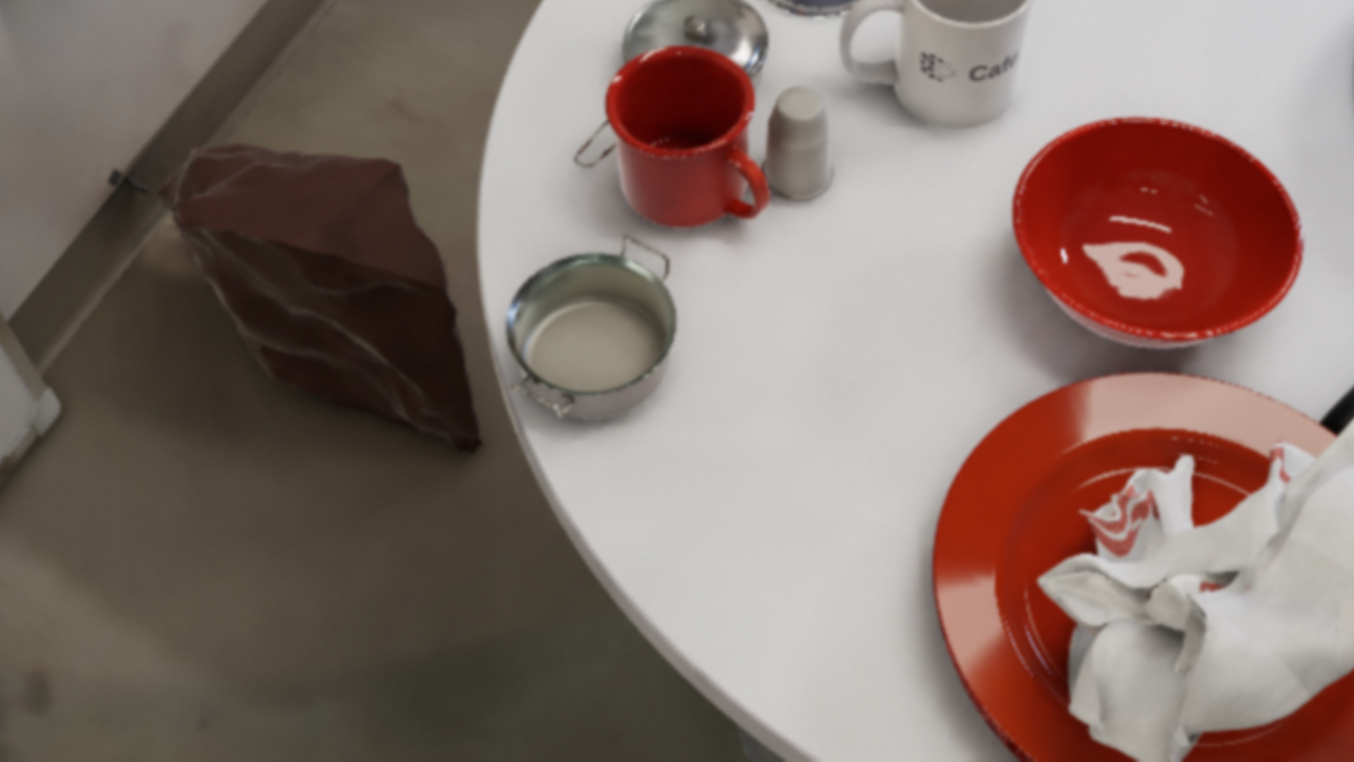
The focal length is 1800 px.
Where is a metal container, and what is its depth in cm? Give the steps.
Location: (570, 323)
Endpoints: (505, 336), (675, 322)
Size in the image = sqrt((675 - 505)**2 + (336 - 322)**2) = 171 px
Real size ~ 10.0 cm
Depth = focal length * real size / size in the image = 1800 * 10.0 / 171 = 105.3 cm
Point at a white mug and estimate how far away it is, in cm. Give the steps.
Location: (973, 39)
Endpoints: (848, 10), (1026, 43)
Size in the image = sqrt((1026 - 848)**2 + (43 - 10)**2) = 181 px
Real size ~ 11.3 cm
Depth = focal length * real size / size in the image = 1800 * 11.3 / 181 = 112.4 cm
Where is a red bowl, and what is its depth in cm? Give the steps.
Location: (1152, 209)
Endpoints: (1014, 231), (1301, 231)
Size in the image = 1301 - 1014 = 287 px
Real size ~ 16.2 cm
Depth = focal length * real size / size in the image = 1800 * 16.2 / 287 = 101.6 cm
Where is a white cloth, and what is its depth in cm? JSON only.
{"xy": [1206, 596], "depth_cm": 79.9}
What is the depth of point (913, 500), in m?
1.00
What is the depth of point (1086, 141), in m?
1.09
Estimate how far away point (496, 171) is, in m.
1.17
